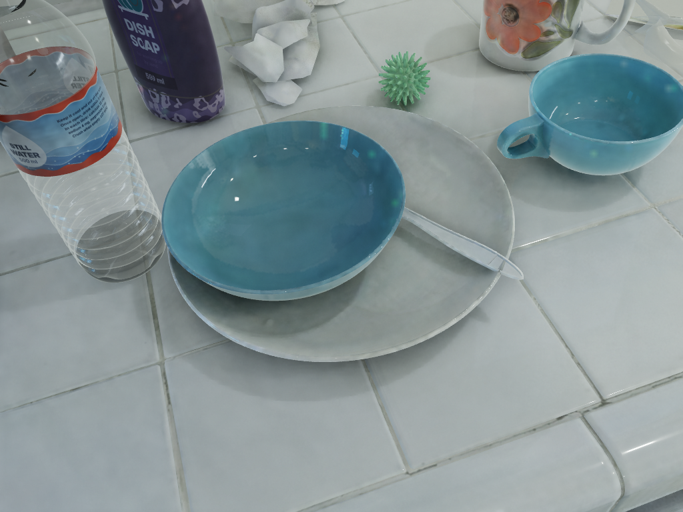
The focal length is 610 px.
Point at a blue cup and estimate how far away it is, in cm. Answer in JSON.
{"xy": [626, 127], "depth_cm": 45.1}
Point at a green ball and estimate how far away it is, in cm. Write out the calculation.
Pixel: (404, 70)
Edge pixels: (379, 75), (428, 80)
Size in the image = √((428 - 379)² + (80 - 75)²) = 49 px
True size ≈ 4.0 cm
Depth = focal length · true size / size in the image = 610 · 4.0 / 49 = 49.8 cm
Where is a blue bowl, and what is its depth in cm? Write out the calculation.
Pixel: (259, 225)
Edge pixels: (162, 210), (403, 210)
Size in the image = 403 - 162 = 241 px
True size ≈ 14.6 cm
Depth = focal length · true size / size in the image = 610 · 14.6 / 241 = 37.0 cm
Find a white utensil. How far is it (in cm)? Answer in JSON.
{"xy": [439, 231], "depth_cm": 38.0}
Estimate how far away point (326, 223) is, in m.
0.404
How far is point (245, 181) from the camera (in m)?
0.417
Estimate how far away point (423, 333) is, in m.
0.326
